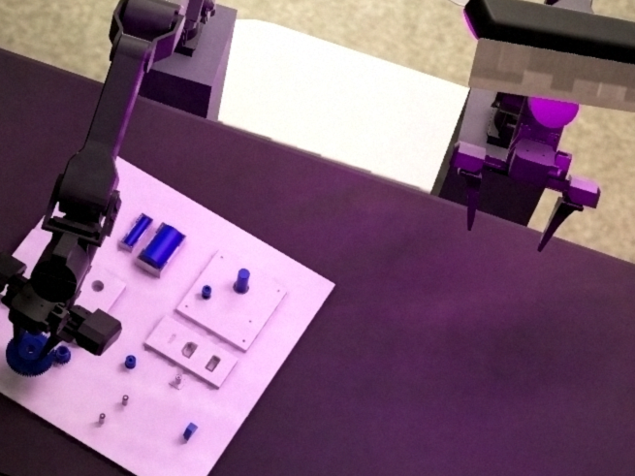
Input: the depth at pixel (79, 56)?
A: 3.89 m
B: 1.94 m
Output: A
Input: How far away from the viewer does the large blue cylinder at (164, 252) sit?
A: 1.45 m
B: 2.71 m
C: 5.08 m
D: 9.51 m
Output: B
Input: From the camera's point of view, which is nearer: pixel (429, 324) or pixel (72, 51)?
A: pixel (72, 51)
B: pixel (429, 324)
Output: B
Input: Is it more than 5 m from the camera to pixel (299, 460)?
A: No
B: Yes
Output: A
